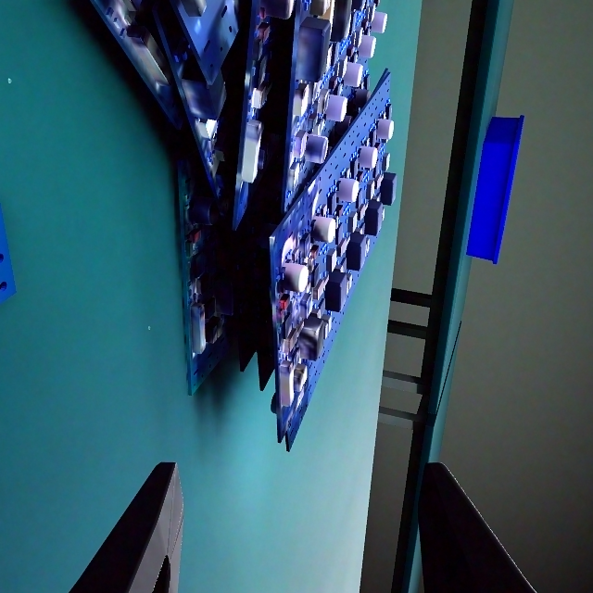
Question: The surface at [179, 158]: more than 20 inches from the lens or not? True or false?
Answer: false

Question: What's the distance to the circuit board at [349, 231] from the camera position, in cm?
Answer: 35.7 centimetres

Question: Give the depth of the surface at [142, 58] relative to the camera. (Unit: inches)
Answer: 7.8 inches

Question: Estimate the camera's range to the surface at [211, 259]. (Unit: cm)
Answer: 29.5 centimetres

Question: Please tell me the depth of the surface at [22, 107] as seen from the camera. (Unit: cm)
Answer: 17.2 centimetres

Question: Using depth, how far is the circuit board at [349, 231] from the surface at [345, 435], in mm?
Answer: 382 millimetres

